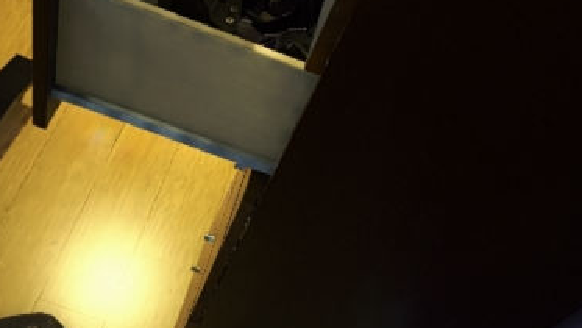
(1) How much distance lies between the surface at (498, 319) and the surface at (401, 214), point to point?
Solution: roughly 226 mm
(2) Does the gap between the lens and the surface at (401, 214) exceed 400 mm? (Y/N)
Solution: Y
(3) Depth check: which is nearer the camera, the surface at (448, 146) or the surface at (498, 319)?
Solution: the surface at (448, 146)
(4) In this photo, does the surface at (21, 0) lie less than 4200 mm from the point the shot was taken from? (Y/N)
Solution: Y
(5) I wonder if the surface at (100, 239) is further away from the camera than the surface at (496, 64). (Y/N)
Solution: Y
(6) distance from camera to the surface at (500, 136)?
Solution: roughly 663 mm
